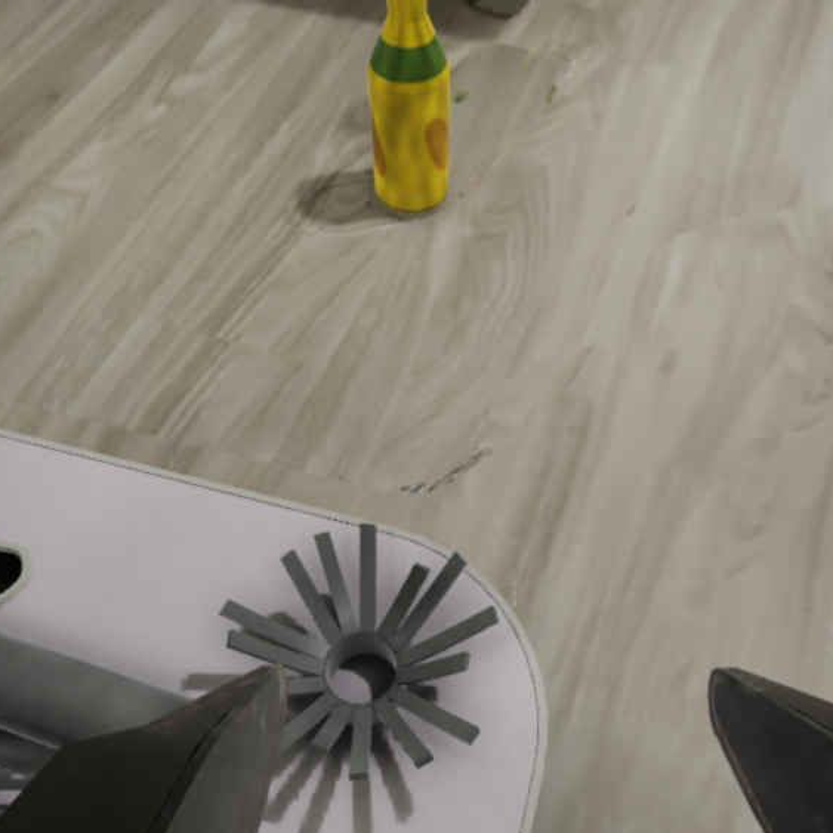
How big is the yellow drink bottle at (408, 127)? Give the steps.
True size ≈ 14.3 cm
Opposite edges: (408, 27), (408, 216)
Size in pixels = 216 − 27 = 189 px
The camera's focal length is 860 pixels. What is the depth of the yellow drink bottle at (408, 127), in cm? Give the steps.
Distance = focal length × true size ÷ size in pixels = 860 × 14.3 ÷ 189 = 65.1 cm
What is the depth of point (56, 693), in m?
0.208
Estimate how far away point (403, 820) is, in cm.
21.3
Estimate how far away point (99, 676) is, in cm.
21.3
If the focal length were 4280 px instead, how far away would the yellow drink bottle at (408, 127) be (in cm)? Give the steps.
Distance = focal length × true size ÷ size in pixels = 4280 × 14.3 ÷ 189 = 323.8 cm
